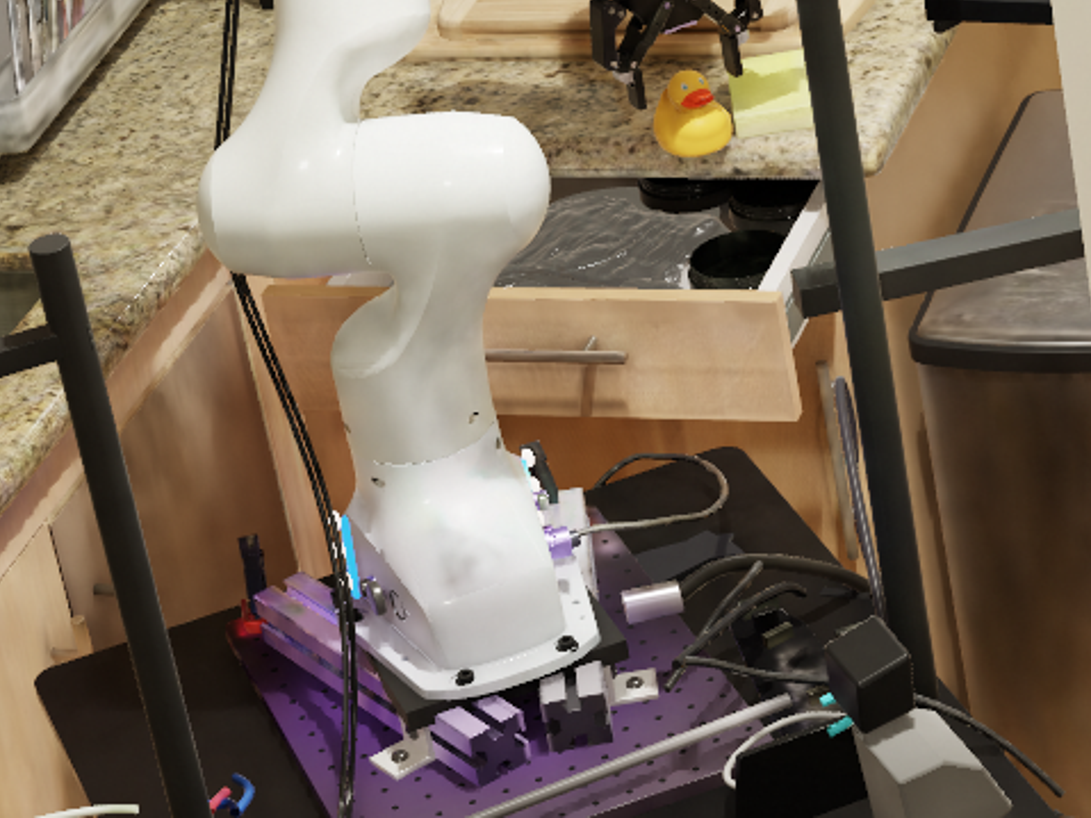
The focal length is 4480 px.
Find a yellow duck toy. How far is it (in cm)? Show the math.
Location: (682, 128)
Edge pixels: (692, 70), (692, 156)
Size in pixels = 156 - 70 = 86 px
Actual size ≈ 7.3 cm
Distance from the camera = focal length · actual size / size in pixels = 4480 · 7.3 / 86 = 380.3 cm
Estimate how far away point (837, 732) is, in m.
3.017
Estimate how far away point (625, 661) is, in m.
3.318
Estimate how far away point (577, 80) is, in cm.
398.9
